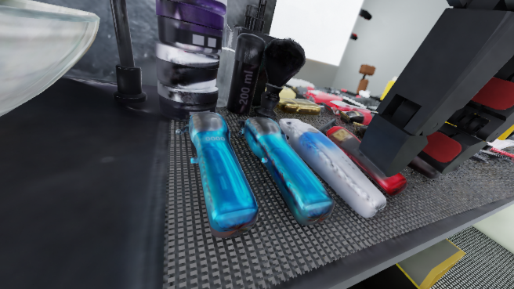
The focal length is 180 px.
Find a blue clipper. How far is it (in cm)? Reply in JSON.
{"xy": [226, 172], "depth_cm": 14.5}
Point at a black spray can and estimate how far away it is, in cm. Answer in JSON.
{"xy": [239, 99], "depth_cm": 33.9}
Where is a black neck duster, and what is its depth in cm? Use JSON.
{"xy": [277, 67], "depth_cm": 31.5}
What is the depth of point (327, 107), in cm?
51.7
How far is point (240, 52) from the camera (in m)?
0.31
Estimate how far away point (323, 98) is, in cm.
56.5
